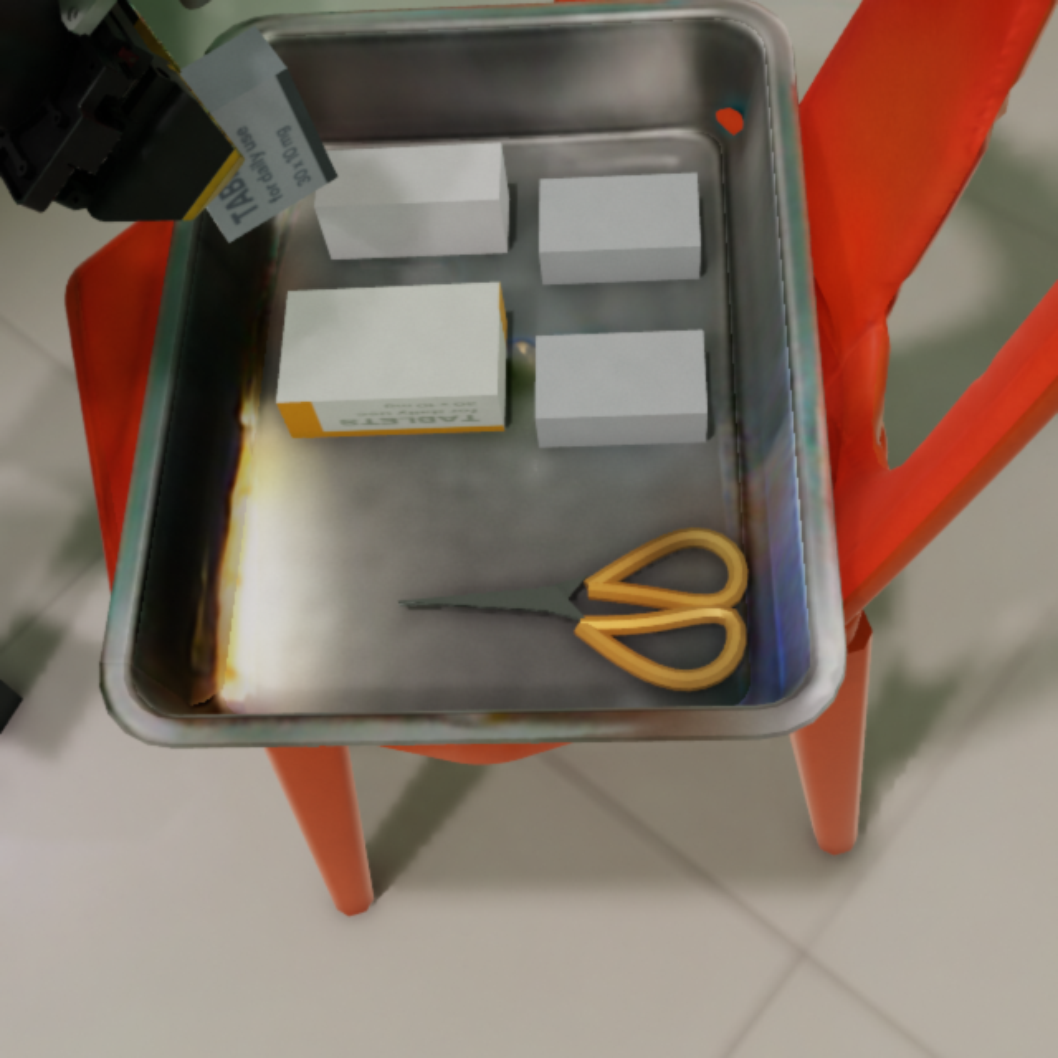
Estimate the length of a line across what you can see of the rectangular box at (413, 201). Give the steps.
True size: about 9.7 cm
Endpoints: (314, 206), (508, 197)
Size in the image = sqrt((508 - 314)^2 + (206 - 197)^2) = 194 px
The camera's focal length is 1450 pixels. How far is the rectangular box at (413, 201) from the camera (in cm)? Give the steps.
Depth = focal length * true size / size in the image = 1450 * 9.7 / 194 = 72.5 cm
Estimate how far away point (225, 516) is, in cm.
68.5
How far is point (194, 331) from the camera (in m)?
0.68
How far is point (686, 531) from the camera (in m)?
0.65
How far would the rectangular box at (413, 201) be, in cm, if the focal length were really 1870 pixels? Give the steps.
Depth = focal length * true size / size in the image = 1870 * 9.7 / 194 = 93.5 cm
